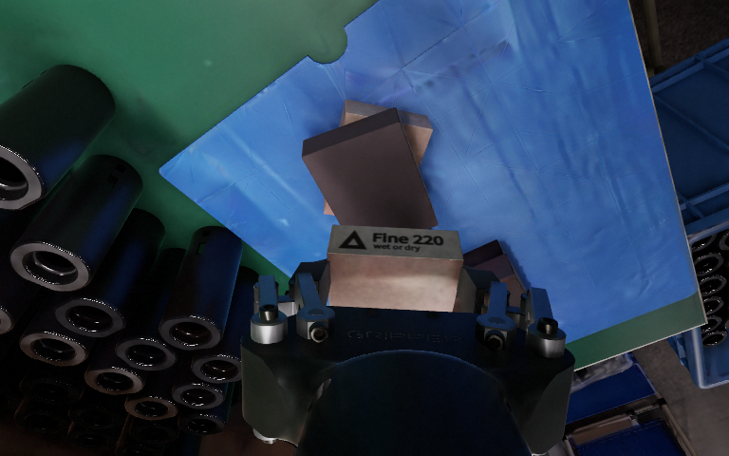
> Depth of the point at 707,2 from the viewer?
1.167m
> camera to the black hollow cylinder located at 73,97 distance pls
0.273m
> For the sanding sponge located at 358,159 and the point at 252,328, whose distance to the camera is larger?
the sanding sponge located at 358,159
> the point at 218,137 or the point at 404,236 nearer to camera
the point at 404,236
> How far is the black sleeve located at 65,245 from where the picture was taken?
0.270m
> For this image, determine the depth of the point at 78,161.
0.345m
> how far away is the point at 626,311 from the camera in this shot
0.523m
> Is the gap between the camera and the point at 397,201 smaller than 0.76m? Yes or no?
yes
